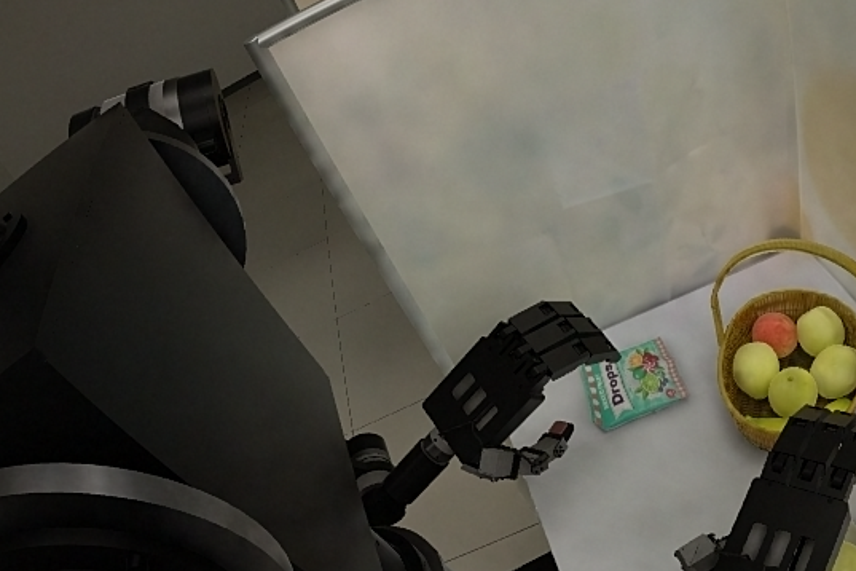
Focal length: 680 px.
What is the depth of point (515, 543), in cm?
179.0
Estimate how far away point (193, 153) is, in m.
0.489
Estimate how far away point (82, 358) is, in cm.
24.5
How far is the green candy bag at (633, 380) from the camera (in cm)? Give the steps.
True size: about 15.0 cm
Endpoints: (588, 399), (675, 364)
Apparent size = sqrt((675 - 588)^2 + (399 - 364)^2) = 94 px
Depth = focal length * true size / apparent size = 680 * 15.0 / 94 = 108.5 cm
